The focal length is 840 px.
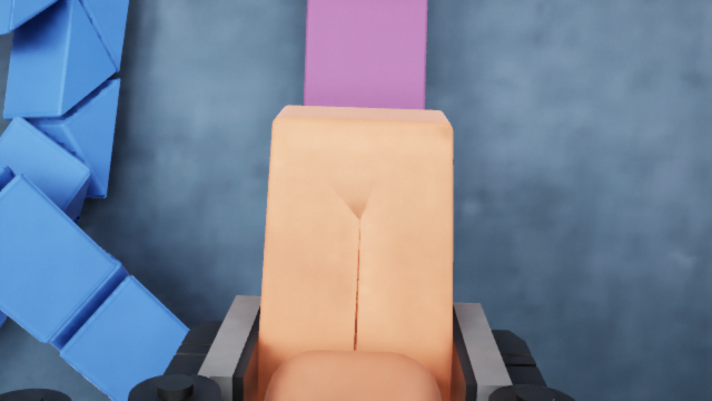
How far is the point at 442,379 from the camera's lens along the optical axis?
133 mm

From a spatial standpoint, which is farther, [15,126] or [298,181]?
[15,126]

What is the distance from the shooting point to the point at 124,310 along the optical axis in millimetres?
195

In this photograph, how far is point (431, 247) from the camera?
137 millimetres

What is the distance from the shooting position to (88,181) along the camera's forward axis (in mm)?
212

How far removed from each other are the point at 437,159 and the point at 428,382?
37 millimetres

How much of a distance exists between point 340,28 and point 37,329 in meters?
0.096

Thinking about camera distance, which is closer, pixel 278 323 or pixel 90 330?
pixel 278 323

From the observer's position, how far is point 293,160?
0.141 metres

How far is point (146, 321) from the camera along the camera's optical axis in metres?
0.198

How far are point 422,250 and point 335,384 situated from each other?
28 millimetres

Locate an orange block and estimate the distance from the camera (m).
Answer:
[329,279], 0.135 m

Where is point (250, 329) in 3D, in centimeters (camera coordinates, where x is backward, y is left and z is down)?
(-13.6, 1.7, 2.1)

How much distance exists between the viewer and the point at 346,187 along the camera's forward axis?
0.140m

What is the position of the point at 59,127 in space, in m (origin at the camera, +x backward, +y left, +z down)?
(-0.208, 0.073, -0.018)

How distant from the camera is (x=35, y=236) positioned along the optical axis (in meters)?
0.182
